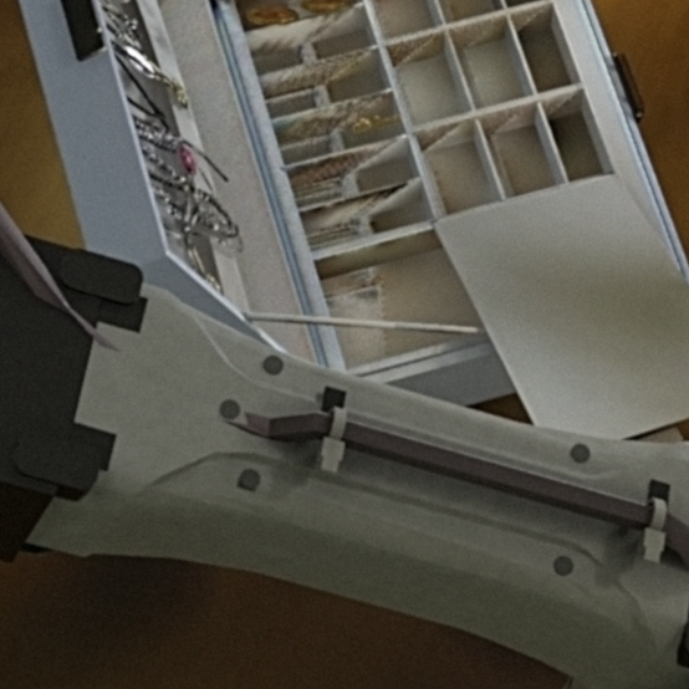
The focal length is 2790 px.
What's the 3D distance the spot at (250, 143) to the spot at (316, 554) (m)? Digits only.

0.58

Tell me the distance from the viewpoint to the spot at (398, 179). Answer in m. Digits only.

1.30

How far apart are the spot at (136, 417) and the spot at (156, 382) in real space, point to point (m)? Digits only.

0.01

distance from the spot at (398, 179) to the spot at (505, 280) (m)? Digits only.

0.09

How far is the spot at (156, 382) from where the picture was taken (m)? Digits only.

0.70

